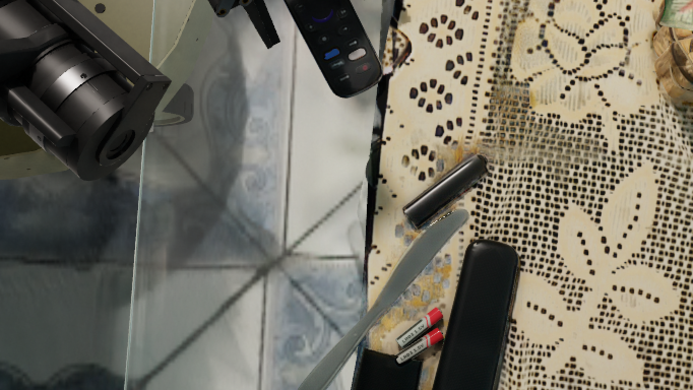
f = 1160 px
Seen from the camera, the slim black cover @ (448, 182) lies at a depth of 96.9 cm.
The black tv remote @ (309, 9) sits 97.3 cm from the camera.
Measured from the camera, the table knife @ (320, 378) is 95.4 cm away.
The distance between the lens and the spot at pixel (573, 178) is 97.8 cm.
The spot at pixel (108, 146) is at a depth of 73.4 cm.
